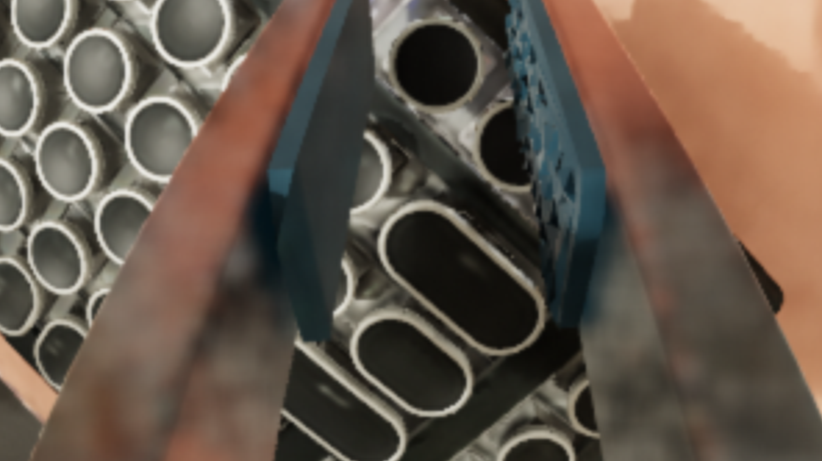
Would you mind estimating how wide the round black keycap @ (x=420, y=62) is (inches)? 0.6
What distance separates the round black keycap @ (x=420, y=62) from the camera (inches)? 4.1
